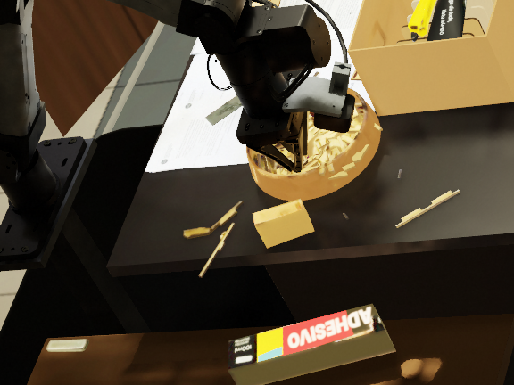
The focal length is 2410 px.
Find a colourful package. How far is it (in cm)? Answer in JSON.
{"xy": [293, 348], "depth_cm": 273.7}
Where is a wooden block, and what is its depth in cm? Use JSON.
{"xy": [295, 215], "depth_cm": 276.1}
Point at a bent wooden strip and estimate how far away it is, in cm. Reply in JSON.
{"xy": [227, 217], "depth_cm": 285.2}
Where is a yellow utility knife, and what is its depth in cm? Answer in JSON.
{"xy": [422, 21], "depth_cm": 284.3}
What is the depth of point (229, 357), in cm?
276.6
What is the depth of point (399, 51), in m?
2.790
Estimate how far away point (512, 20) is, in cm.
281.7
